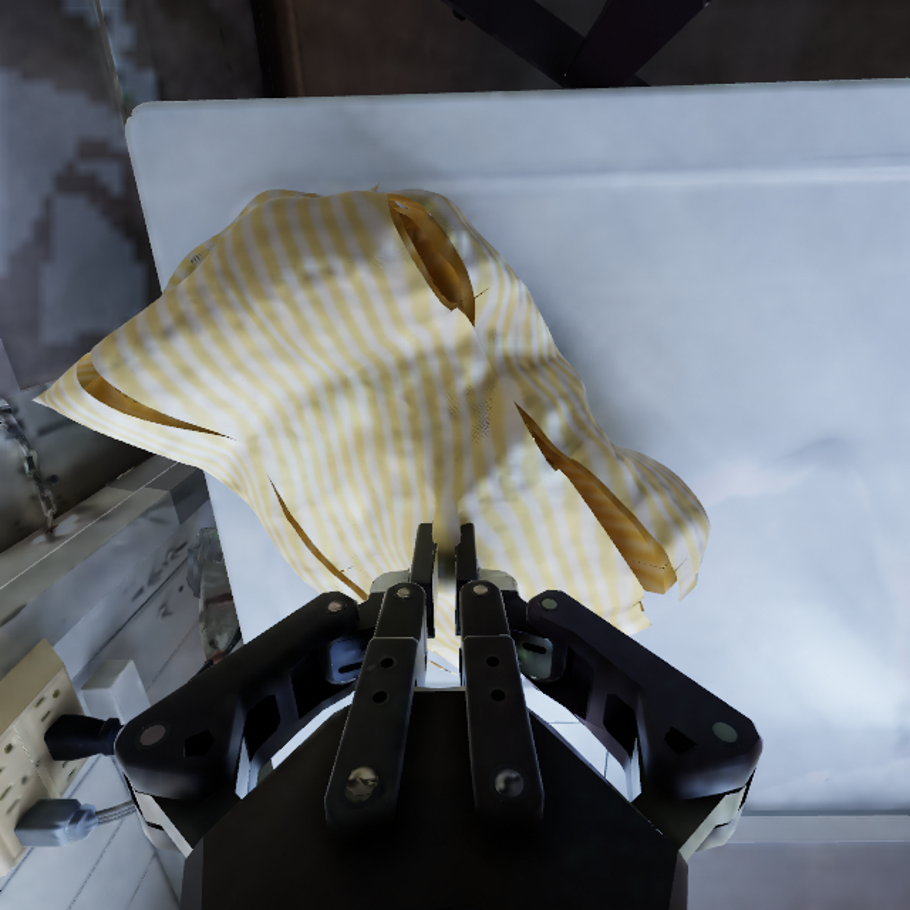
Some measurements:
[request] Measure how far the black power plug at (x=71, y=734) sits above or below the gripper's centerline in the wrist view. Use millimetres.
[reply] Down 187 millimeters.
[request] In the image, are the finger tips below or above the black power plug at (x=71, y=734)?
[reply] Above.
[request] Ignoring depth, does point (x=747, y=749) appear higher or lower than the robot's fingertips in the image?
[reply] Lower.
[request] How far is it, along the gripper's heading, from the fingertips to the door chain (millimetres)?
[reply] 219 millimeters.
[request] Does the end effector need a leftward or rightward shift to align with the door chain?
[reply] Left.
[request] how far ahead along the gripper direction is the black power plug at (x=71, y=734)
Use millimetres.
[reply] 68 millimeters.
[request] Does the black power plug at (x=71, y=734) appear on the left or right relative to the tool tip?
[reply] Left.
